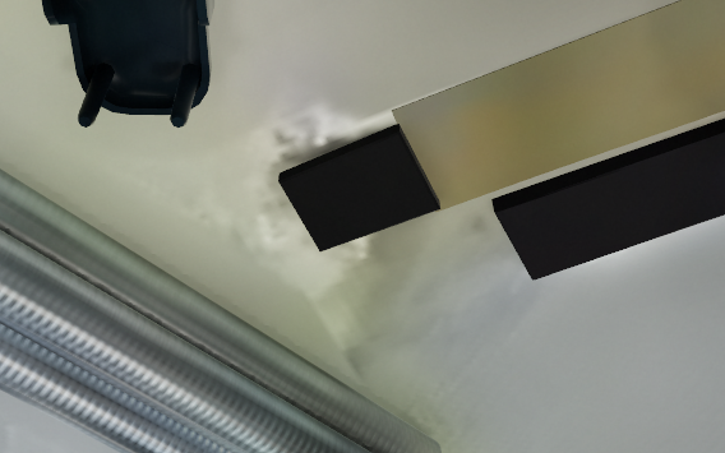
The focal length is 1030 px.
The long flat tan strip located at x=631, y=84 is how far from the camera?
20.0 cm.
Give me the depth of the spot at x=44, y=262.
20.0 cm.
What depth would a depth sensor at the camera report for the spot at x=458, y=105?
20.2 cm.
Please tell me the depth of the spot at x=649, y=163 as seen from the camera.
20.5 cm.
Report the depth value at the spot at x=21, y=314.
19.7 cm.
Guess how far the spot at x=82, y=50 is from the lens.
18.7 cm.
